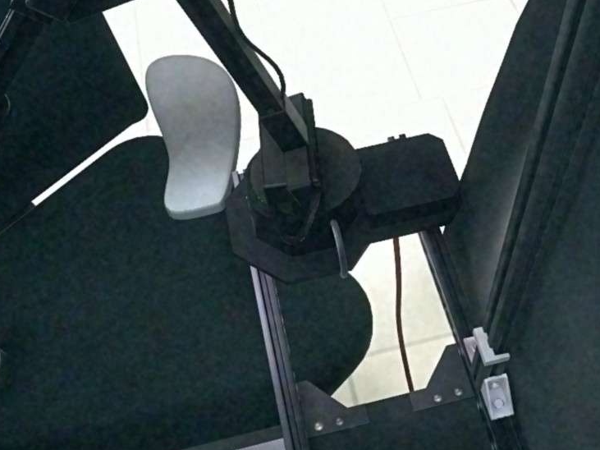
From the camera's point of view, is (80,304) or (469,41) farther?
(469,41)

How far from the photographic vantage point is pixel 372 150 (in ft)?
2.391

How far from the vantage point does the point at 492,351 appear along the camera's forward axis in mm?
536

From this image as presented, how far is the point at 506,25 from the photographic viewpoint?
1923mm

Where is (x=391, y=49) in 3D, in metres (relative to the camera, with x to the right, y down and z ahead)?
(0.247, -0.471, 1.920)

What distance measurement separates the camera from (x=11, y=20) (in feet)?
1.582

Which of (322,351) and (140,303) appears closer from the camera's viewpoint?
(322,351)

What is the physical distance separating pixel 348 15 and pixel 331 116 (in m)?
0.370

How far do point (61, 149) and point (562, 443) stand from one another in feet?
2.633

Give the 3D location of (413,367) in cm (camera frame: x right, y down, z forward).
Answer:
(22.8, 28.6, 144.6)

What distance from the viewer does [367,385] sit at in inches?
56.60

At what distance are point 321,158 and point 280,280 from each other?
0.406 feet

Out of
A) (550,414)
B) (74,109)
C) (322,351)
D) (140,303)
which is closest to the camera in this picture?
(550,414)

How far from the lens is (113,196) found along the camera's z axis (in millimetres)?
1071

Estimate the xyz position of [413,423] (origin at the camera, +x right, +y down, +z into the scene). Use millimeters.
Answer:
(99, 173, 632)

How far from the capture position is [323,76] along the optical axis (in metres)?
1.893

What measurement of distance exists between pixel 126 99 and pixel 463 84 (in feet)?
3.336

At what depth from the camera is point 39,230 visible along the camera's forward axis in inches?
41.47

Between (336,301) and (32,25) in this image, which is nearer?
(32,25)

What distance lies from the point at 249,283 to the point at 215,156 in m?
0.177

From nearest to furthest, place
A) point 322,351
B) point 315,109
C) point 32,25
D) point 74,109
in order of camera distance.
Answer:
1. point 32,25
2. point 322,351
3. point 74,109
4. point 315,109

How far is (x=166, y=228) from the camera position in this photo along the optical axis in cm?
103.1

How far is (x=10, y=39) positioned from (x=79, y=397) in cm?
54.0
